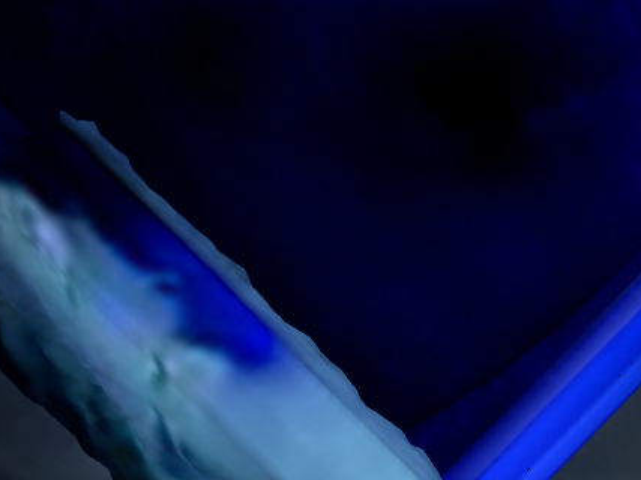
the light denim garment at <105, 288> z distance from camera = 1.25 m
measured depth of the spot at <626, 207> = 1.61 m
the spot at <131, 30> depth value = 1.48 m
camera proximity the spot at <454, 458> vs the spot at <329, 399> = the spot at <329, 399>
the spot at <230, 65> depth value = 1.50 m
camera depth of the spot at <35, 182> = 1.26 m
